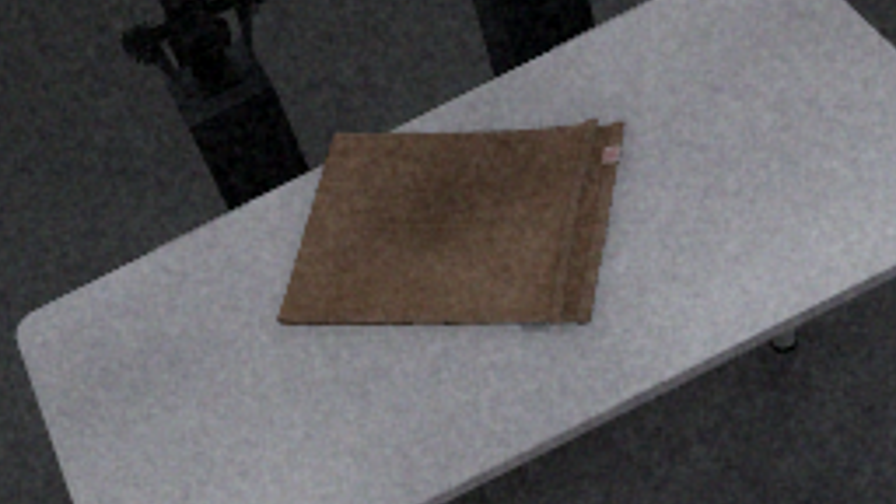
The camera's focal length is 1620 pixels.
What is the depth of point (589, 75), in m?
2.213
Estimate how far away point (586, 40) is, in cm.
225.5
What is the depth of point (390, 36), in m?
3.600
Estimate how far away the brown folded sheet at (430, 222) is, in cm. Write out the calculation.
True size ≈ 40.6 cm
Opposite edges: (308, 222), (609, 222)
Apparent size = 609 - 308 = 301 px
Depth = focal length * true size / apparent size = 1620 * 40.6 / 301 = 218.5 cm
